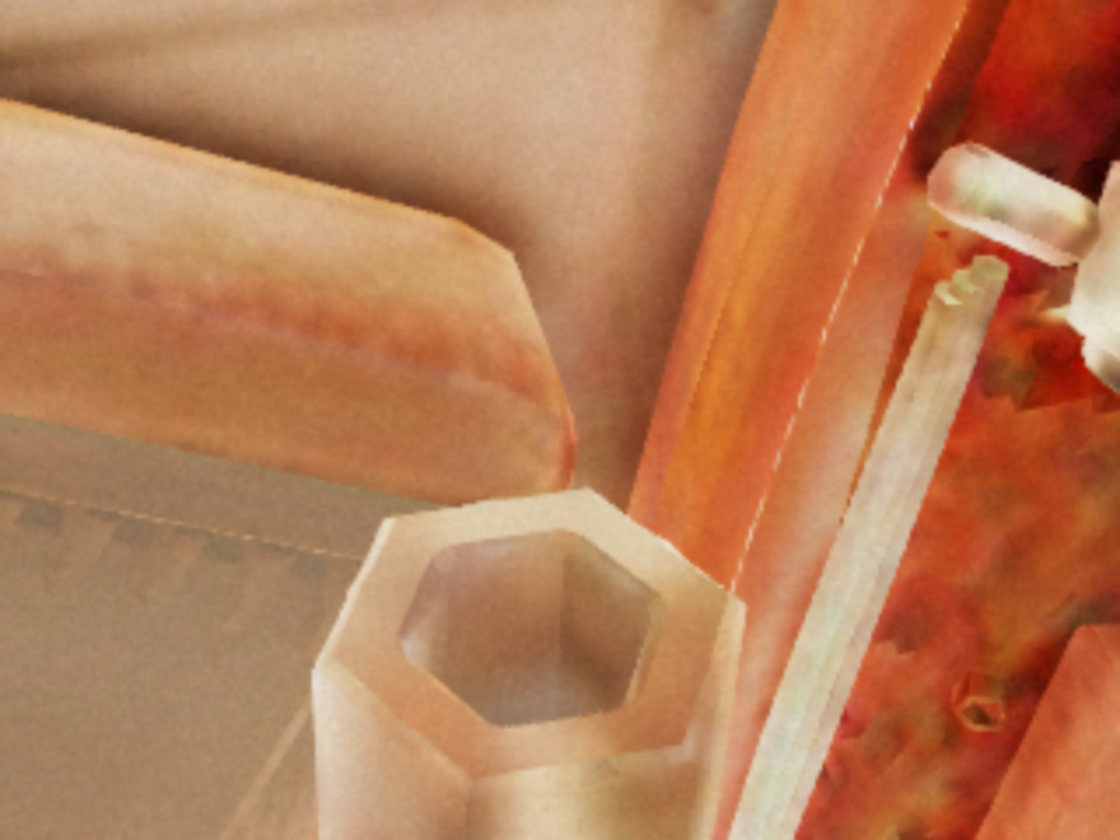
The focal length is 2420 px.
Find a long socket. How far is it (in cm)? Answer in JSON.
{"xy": [491, 792], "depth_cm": 9.1}
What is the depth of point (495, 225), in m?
0.25
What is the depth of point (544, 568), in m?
0.10
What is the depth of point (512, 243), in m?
0.25
